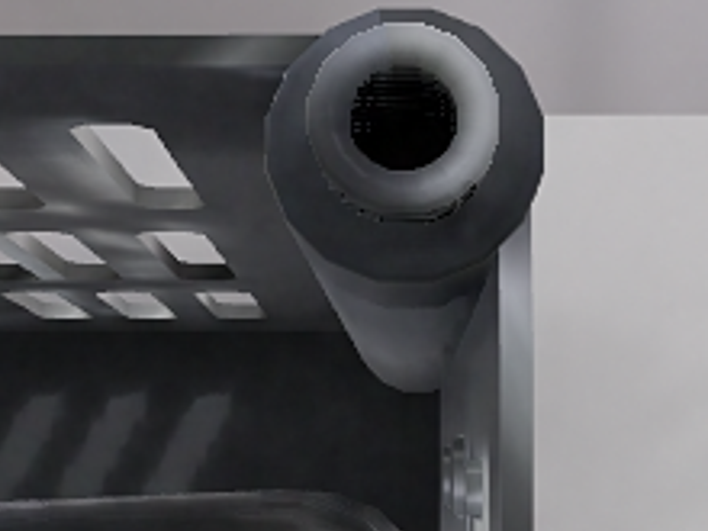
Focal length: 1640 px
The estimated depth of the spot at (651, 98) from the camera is 121 centimetres.
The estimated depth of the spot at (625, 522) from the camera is 29 centimetres.
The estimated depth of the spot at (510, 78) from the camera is 13 centimetres.
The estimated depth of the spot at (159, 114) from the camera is 14 centimetres.
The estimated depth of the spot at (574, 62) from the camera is 122 centimetres.
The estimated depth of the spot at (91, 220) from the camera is 19 centimetres.
